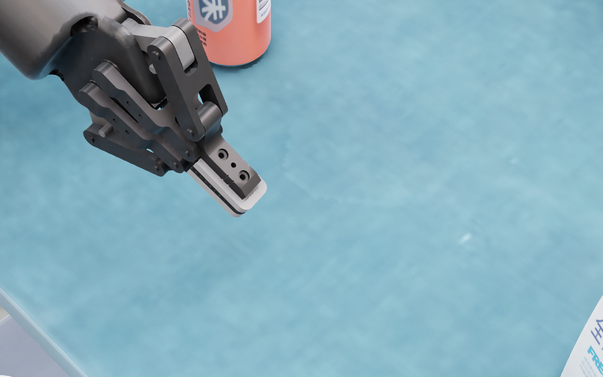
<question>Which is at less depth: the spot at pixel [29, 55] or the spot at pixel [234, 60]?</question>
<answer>the spot at pixel [29, 55]</answer>
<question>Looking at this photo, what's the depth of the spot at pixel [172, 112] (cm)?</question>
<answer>58.1 centimeters</answer>
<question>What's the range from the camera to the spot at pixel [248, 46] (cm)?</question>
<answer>75.6 centimeters</answer>
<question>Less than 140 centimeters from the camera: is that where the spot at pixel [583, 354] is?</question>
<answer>yes</answer>
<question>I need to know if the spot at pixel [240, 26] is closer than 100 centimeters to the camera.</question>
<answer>yes</answer>
